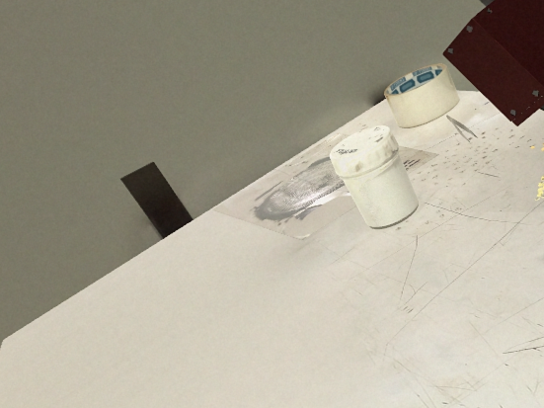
Find the depth of the surface at 310,160.
From the viewpoint of this photo, the surface at 310,160 is 961mm away.
Quick check: how far is the surface at 348,166 from the white jar at 383,190?
The estimated distance from the white jar at 383,190 to the surface at 348,166 is 43mm.
Depth reading at the white jar at 383,190?
The distance from the camera to the white jar at 383,190 is 612mm.
Give the depth of the surface at 248,204 relative to the camera.
The distance from the camera to the surface at 248,204 comes out to 924mm.
Judging from the image, how far is the surface at 248,204 from the surface at 386,194?
The surface at 248,204 and the surface at 386,194 sit about 344mm from each other.
Could you estimate how far the surface at 386,194 is from the camera?
From where the picture was taken, the surface at 386,194 is about 613mm away.
